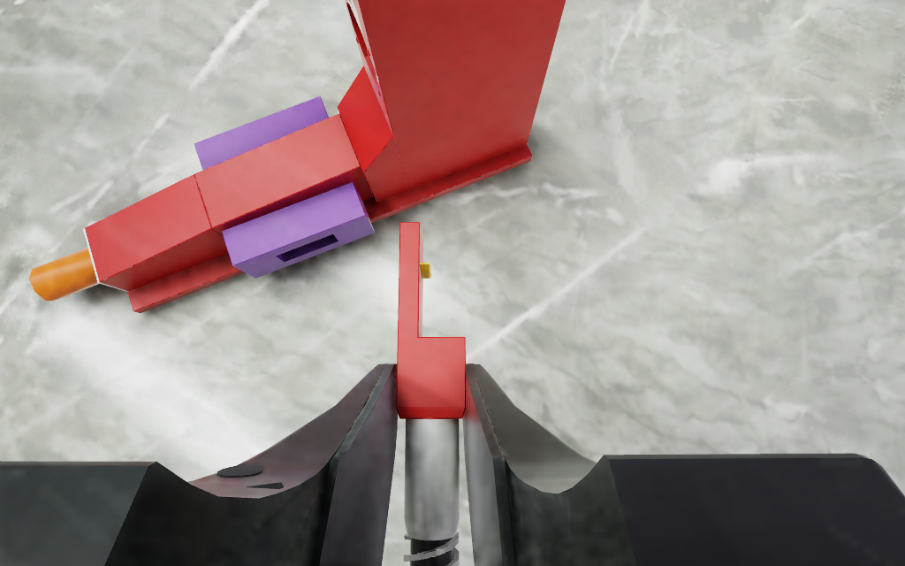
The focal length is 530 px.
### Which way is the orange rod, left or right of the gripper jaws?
Left

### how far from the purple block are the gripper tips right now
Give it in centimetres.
Approximately 9.3 cm

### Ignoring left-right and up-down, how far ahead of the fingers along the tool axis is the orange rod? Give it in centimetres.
Approximately 6.4 cm

